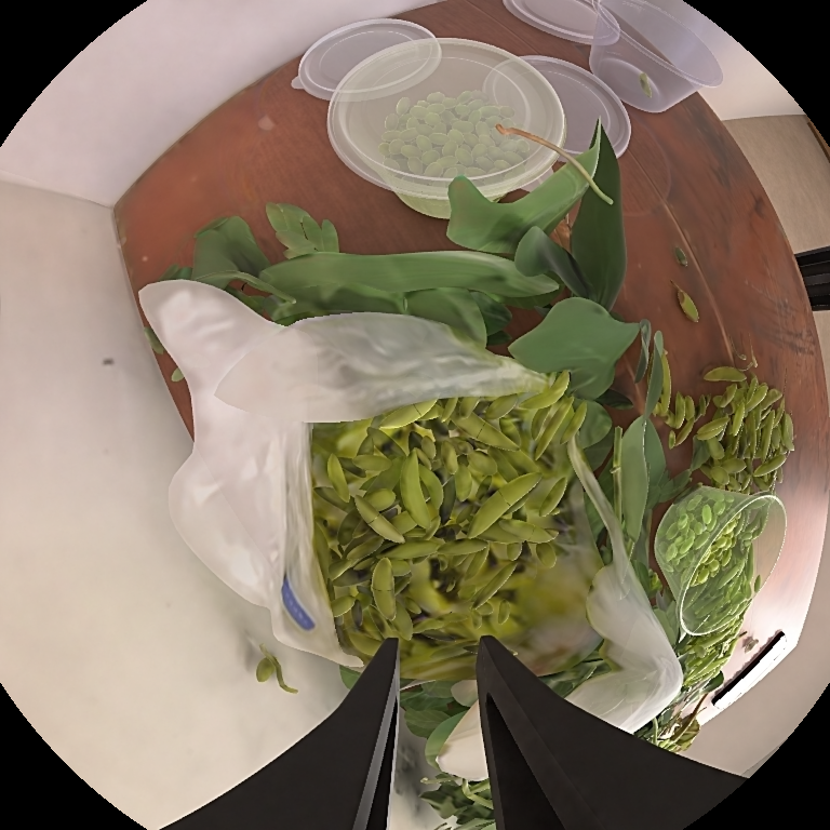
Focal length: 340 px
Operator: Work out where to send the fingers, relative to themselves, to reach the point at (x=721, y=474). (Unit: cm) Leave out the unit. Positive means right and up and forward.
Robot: (+21.9, +0.2, +10.4)
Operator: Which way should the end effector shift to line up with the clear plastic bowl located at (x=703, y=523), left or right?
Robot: right
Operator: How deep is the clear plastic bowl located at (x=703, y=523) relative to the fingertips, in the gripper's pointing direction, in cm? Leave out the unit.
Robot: 8.3
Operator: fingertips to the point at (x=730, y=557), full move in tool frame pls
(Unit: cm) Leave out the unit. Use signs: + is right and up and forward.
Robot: (+25.5, -7.1, +9.6)
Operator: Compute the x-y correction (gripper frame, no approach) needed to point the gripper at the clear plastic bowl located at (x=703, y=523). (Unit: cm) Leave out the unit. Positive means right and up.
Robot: (+18.2, -2.2)
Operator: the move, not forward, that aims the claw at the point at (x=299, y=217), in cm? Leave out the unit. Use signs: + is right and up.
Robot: (-8.4, +17.5)
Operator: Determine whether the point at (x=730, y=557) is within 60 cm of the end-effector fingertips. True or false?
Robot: True.
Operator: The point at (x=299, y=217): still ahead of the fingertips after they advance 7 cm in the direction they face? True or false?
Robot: True.
